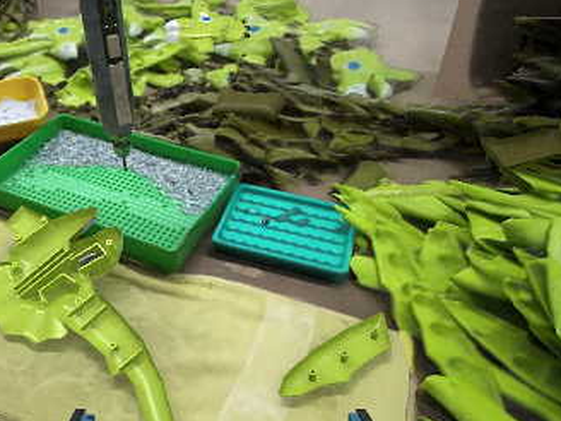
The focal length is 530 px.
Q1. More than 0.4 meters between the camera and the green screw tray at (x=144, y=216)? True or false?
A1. true

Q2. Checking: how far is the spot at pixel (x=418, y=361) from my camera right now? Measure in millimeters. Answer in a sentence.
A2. The camera is separated from the spot at pixel (x=418, y=361) by 434 millimeters.

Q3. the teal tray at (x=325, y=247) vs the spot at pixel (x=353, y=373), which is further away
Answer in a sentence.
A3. Between the teal tray at (x=325, y=247) and the spot at pixel (x=353, y=373), the one lying at greater depth is the teal tray at (x=325, y=247).

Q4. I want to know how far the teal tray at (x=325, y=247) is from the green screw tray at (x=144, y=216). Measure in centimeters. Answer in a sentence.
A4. The teal tray at (x=325, y=247) and the green screw tray at (x=144, y=216) sit about 18.3 centimeters from each other.

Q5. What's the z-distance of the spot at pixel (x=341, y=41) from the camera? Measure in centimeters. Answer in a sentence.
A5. From where the picture was taken, the spot at pixel (x=341, y=41) is about 88.1 centimeters away.

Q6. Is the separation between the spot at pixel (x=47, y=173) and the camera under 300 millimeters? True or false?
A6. false

